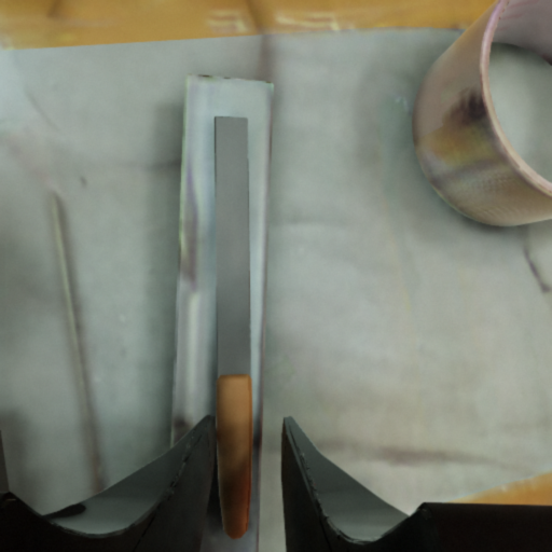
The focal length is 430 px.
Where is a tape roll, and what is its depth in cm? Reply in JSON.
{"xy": [463, 96], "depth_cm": 15.1}
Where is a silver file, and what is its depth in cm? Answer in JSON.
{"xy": [231, 301], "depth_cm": 14.7}
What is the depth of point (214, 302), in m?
0.152
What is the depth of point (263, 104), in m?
0.156
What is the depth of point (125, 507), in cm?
7.1
